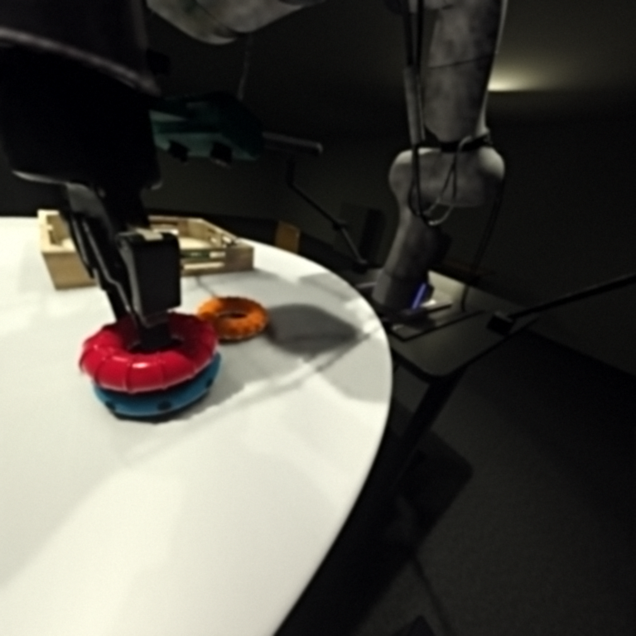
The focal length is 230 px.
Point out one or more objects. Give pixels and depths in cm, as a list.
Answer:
- wooden box (188,237): 63.4 cm
- orange ring (222,330): 27.2 cm
- red ring (125,371): 15.6 cm

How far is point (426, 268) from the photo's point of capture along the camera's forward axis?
62.6 centimetres

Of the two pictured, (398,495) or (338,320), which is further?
(398,495)

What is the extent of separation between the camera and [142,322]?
18.5 centimetres

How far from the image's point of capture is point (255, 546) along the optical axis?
129 millimetres

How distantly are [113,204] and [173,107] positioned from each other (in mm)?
85

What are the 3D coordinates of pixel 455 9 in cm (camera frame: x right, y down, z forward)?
(20.9, -47.0, 35.8)

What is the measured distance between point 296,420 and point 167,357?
4.48 inches

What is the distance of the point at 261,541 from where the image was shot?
0.13 metres

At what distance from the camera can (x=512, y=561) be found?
108.9cm

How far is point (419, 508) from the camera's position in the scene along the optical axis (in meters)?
1.22

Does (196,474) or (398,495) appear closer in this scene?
(196,474)

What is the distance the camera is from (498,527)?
1.20 m

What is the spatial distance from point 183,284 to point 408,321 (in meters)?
0.51

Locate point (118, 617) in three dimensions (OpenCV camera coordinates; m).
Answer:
(-0.087, 0.130, 0.102)

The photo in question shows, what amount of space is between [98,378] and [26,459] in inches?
2.37

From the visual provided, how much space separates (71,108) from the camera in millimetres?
118

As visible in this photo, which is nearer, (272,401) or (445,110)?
(272,401)
